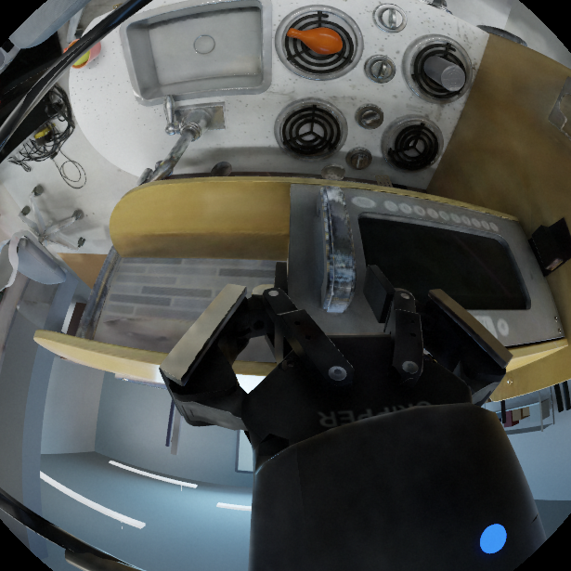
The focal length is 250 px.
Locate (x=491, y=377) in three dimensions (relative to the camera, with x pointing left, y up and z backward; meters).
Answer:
(-0.084, -0.038, -0.075)

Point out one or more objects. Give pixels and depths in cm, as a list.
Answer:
- chair (14, 249): 78.4 cm
- sink (207, 44): 29.1 cm
- faucet (165, 168): 28.4 cm
- grey cylinder (454, 74): 20.9 cm
- stove knob (389, 19): 19.5 cm
- orange toy (324, 45): 23.1 cm

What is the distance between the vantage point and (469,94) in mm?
277

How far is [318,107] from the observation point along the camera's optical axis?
35.4 cm

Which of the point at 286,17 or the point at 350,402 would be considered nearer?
the point at 350,402

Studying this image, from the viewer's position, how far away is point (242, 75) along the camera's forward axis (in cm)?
34.9

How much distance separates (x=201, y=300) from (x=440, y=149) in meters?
0.510

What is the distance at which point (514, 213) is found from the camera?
0.243 metres

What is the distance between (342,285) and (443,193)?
1.456 feet

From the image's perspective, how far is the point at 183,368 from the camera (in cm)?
7.2

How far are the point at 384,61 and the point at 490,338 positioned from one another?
1.353 feet

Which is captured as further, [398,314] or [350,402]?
[398,314]

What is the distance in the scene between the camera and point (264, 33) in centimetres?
24.3

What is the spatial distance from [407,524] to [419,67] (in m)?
0.493

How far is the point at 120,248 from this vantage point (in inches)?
12.65

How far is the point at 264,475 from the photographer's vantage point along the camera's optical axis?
4.6cm

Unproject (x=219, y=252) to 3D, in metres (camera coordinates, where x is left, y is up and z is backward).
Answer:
(0.089, 0.045, -0.331)

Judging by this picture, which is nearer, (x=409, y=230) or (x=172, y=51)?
(x=409, y=230)
